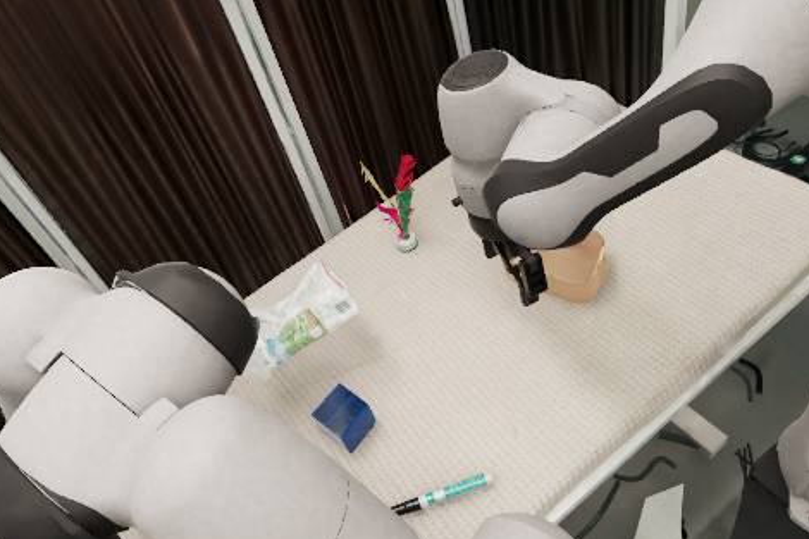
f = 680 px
For my lab report, what is the width of the blue box at (348, 419) in inches? Digits only.
3.2
